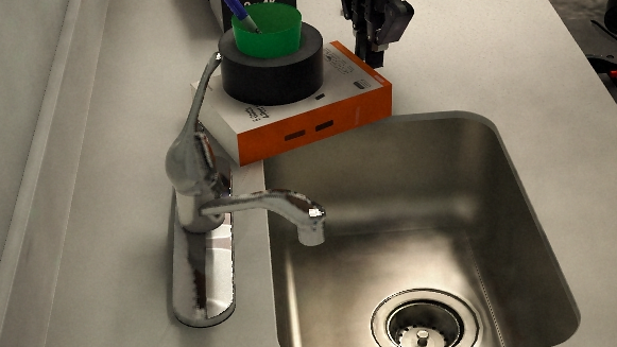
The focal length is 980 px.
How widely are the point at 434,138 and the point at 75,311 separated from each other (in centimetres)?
48.2

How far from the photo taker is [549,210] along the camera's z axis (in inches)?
38.41

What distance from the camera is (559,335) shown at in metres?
0.936

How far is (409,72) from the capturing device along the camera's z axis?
121.0cm

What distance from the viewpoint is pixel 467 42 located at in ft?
4.155

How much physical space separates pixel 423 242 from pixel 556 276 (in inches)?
10.65

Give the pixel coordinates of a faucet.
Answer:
(196,208)

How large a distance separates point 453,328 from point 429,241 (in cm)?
13.3

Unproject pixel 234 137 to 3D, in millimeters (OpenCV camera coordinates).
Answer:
(-79, -39, 1045)

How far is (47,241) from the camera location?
2.948 ft

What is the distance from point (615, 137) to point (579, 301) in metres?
0.278

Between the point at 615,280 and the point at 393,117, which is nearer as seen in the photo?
the point at 615,280

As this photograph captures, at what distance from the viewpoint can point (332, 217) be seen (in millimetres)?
1208

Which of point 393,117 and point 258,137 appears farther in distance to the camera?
point 393,117

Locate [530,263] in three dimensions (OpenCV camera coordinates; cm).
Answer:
(23.2, 9.4, 101.8)

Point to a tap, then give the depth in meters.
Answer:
(195, 250), 0.918 meters

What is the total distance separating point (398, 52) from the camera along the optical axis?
125.2cm

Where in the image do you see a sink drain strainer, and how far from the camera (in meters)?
(427,323), 1.106 meters

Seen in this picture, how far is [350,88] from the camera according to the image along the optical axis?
1101 mm

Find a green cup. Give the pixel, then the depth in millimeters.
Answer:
(284, 20), 1112 millimeters

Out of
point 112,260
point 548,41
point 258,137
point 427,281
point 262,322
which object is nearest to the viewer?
point 262,322
